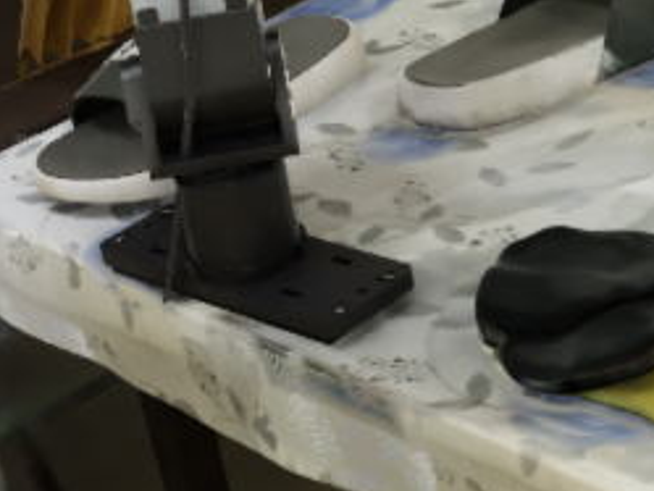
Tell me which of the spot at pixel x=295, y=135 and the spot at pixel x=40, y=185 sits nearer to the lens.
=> spot at pixel x=295, y=135
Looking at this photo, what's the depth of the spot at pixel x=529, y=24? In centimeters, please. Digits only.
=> 122.8
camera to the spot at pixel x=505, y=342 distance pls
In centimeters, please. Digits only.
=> 87.3
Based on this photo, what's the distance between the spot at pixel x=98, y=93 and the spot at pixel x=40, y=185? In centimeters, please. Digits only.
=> 7.3
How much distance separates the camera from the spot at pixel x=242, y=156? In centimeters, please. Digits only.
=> 95.3
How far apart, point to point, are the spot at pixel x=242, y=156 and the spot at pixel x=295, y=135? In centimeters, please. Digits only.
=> 3.1
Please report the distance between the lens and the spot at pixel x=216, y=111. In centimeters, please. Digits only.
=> 95.2
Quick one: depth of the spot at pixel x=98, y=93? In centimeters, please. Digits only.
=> 115.7
